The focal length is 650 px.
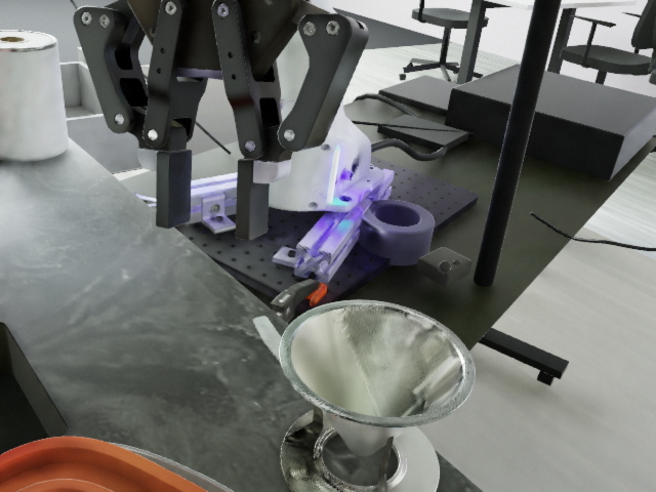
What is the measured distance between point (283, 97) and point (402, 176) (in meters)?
0.377

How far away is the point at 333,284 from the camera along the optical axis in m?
0.794

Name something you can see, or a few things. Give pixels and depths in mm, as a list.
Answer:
- silver metal coffee dripper (365, 365): 405 mm

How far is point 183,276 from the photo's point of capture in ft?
1.863

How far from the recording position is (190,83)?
304 mm

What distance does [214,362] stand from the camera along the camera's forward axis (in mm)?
471

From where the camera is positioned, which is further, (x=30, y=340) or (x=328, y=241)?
(x=328, y=241)

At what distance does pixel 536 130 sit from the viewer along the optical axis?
49.87 inches

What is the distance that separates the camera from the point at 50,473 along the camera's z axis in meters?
0.315

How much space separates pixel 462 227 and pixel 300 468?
2.183 ft

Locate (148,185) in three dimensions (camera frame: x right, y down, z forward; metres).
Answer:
(-0.280, -0.095, 1.010)

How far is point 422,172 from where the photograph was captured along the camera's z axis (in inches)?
45.93

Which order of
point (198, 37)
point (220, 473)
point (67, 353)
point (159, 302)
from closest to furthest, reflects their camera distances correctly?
point (198, 37)
point (220, 473)
point (67, 353)
point (159, 302)

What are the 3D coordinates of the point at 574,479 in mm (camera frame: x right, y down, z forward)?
(586, 555, 1541)

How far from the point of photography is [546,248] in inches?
37.84

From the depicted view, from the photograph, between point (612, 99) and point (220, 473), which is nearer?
point (220, 473)

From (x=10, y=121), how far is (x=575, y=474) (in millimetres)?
1437

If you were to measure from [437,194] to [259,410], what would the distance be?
69.1 cm
